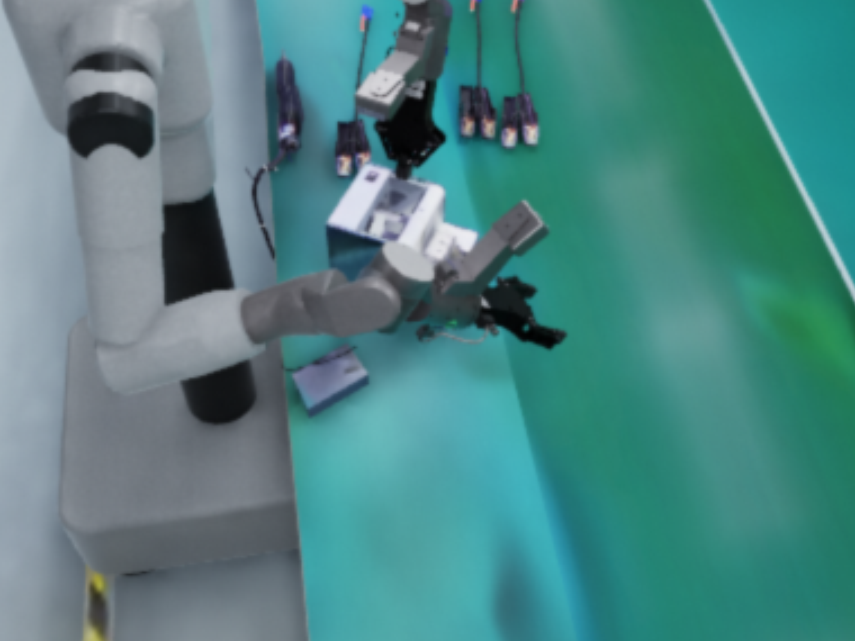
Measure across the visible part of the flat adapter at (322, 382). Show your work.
Real span ≈ 9.2 cm
Edges: (299, 396), (359, 361)
Span in the image = √((359 − 299)² + (396 − 361)²) = 69 px
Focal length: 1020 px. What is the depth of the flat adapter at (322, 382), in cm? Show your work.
Distance from the camera = focal length × real span ÷ span in the image = 1020 × 9.2 ÷ 69 = 136.0 cm
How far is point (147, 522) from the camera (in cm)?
175.4
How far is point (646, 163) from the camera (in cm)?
163.6
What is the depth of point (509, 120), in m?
1.676
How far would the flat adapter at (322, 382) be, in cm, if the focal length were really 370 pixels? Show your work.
Distance from the camera = focal length × real span ÷ span in the image = 370 × 9.2 ÷ 69 = 49.3 cm
